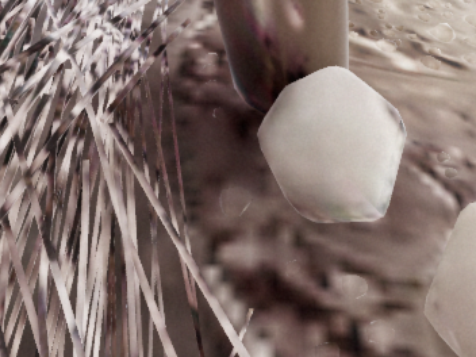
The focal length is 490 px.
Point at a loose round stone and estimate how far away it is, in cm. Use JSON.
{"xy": [345, 144], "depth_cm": 19.4}
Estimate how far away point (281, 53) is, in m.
0.245
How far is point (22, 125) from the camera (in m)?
0.249
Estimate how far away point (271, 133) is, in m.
0.222
